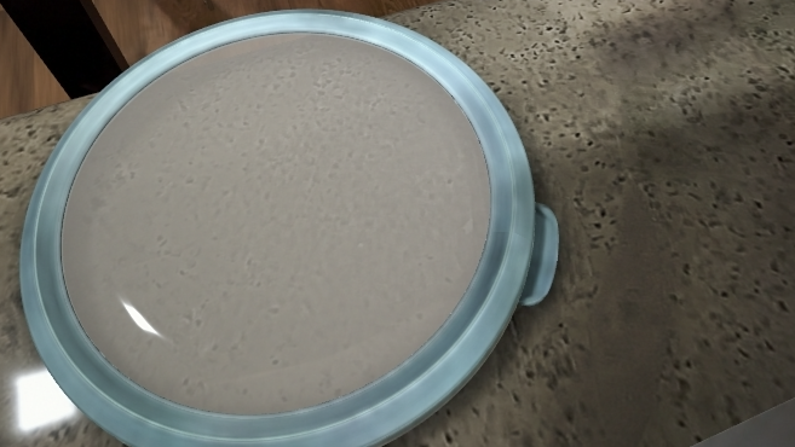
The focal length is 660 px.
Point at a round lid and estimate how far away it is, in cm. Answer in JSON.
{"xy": [156, 241], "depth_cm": 27.2}
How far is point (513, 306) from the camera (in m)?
0.252
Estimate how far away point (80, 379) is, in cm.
24.4
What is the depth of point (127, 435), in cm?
23.5
